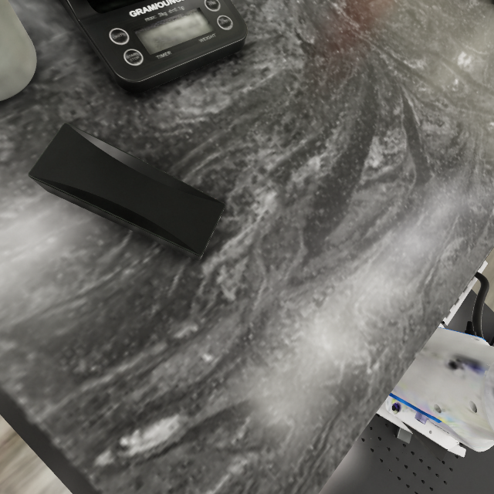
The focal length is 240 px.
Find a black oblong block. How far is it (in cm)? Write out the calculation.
Position in the image: (174, 214)
Opposite edges: (44, 150), (212, 234)
Span in the image = √((212 - 44)² + (234 - 150)²) = 188 px
Physical span ≈ 11.9 cm
Depth = focal length · physical span / span in the image = 240 · 11.9 / 188 = 15.2 cm
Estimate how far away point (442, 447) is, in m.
0.41
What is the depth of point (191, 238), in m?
0.17
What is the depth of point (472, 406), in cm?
29.9
